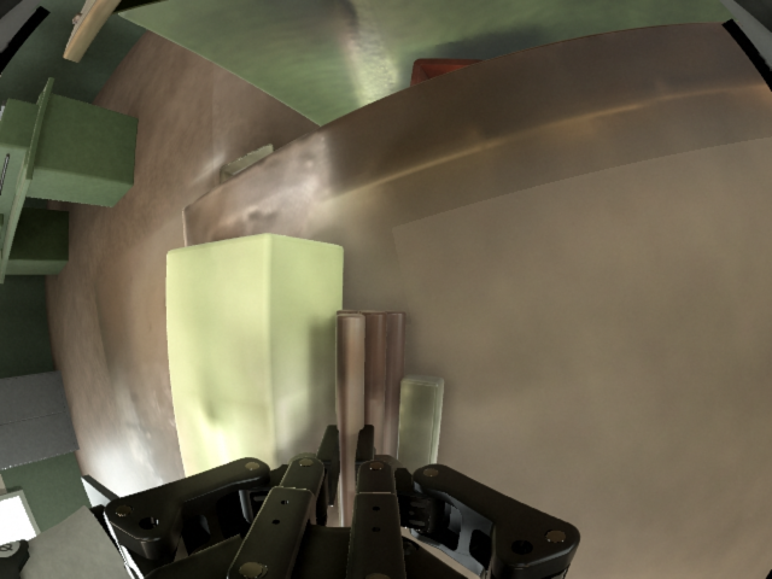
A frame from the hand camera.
the metal shaft at [398, 341] left-right relation to gripper: right
required vertical end effector shift to the metal shaft at [398, 341], wrist frame: up by 0.049 m
camera-to-metal shaft at [398, 341] distance: 0.160 m
